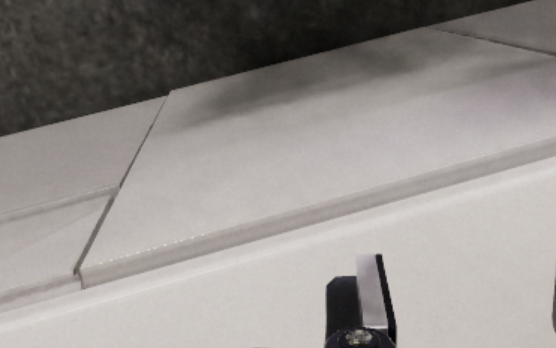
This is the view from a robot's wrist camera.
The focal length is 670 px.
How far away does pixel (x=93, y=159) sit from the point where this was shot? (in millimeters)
767 mm
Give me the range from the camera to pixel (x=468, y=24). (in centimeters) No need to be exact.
102 cm
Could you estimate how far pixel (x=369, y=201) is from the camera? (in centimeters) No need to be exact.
44 cm
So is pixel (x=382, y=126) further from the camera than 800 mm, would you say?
No
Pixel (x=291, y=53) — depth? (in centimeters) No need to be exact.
124 cm
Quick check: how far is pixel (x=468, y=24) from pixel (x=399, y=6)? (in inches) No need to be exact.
9 in
